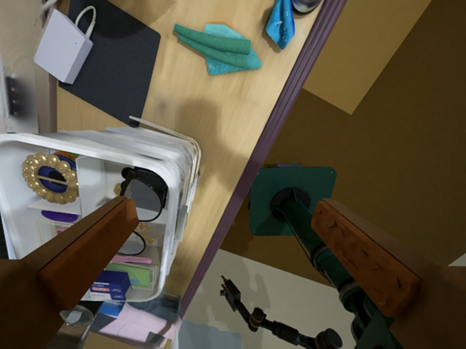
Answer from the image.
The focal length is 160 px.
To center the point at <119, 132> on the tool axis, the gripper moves 17.6 cm to the left and 1.3 cm up.
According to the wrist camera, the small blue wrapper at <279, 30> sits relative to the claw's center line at 18.4 cm up.
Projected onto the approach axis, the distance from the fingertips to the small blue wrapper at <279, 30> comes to 33.9 cm.
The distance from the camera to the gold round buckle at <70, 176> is 19.1 cm.
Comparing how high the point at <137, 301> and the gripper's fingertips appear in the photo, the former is lower.
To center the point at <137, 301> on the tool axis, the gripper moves 14.2 cm to the left and 24.9 cm down.
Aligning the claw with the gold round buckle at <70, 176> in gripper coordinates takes 17.8 cm to the left and 2.8 cm down.
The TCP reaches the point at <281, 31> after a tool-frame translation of 10.9 cm to the right, 18.2 cm up and 33.9 cm forward.
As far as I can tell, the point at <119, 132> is 27.9 cm from the camera.
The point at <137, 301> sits 30.9 cm from the gripper's fingertips.
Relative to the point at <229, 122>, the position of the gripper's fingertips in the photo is lower.
